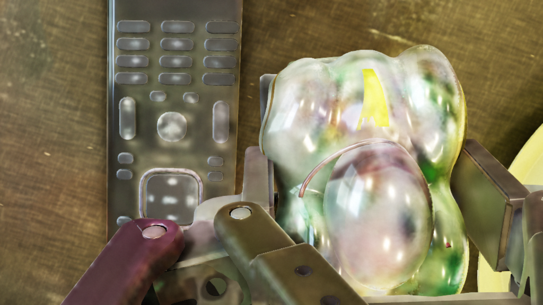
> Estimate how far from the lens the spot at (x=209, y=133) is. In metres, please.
Close to 0.223 metres.
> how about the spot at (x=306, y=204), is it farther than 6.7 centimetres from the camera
Yes
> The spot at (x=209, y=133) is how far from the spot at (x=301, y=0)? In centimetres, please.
I'd say 6.9 centimetres.
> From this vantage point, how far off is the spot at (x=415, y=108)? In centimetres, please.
Looks like 14.6 centimetres.
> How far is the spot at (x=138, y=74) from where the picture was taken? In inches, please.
Maybe 8.6 inches.
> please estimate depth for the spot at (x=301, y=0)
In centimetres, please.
Looks like 23.5 centimetres.
